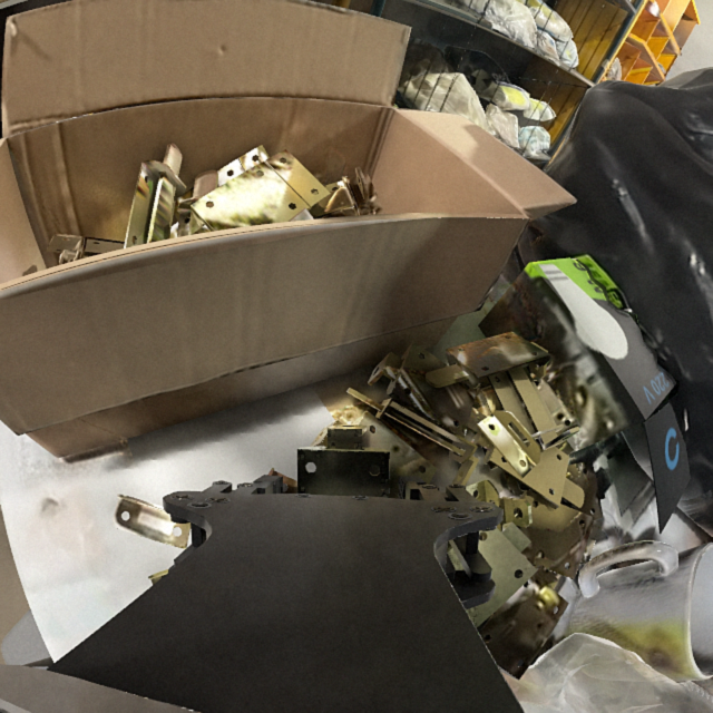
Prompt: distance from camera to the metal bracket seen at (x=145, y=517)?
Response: 6 in

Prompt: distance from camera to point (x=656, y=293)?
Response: 8 in

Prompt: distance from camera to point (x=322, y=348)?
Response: 6 in

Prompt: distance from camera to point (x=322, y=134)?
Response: 8 in

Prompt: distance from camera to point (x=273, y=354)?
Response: 6 in

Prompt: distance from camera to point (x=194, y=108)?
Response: 6 in

